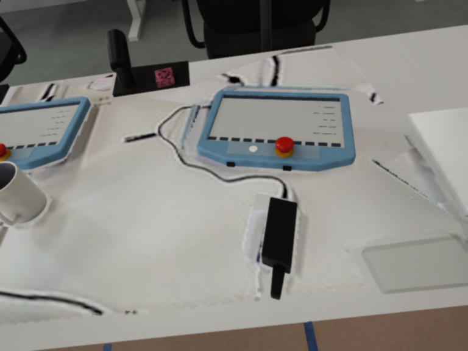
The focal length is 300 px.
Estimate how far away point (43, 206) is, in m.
0.591
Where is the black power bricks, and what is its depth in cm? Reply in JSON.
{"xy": [282, 222], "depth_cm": 49.4}
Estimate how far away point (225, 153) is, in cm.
57.4
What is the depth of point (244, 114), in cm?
65.8
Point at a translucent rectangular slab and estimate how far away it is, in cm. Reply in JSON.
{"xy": [442, 264], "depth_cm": 43.6}
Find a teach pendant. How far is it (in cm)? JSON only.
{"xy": [230, 129], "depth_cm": 62.8}
